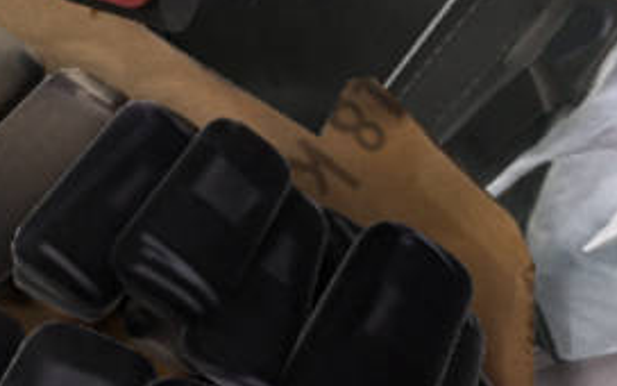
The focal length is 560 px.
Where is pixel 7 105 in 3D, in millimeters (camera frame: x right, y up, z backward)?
(-117, 34, -204)

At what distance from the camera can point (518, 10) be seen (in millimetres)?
525

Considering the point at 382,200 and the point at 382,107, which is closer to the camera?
the point at 382,200

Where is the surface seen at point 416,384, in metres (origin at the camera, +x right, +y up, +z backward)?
(0.032, -0.058, -0.180)

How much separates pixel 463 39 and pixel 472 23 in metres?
0.02

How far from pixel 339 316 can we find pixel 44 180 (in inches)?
4.44

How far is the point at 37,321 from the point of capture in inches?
7.57

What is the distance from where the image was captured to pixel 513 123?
48.0 cm

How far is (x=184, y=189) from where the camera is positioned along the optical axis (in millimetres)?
186

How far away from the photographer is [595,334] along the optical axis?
44.7cm

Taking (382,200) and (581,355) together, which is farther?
(581,355)

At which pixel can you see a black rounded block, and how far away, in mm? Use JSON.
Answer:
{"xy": [94, 198], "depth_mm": 175}

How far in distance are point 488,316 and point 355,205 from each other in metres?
0.08

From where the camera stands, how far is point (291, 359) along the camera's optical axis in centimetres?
17.3

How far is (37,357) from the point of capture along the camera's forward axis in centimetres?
14.8

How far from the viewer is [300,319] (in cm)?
18.8

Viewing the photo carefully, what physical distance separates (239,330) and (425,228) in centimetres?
14.2
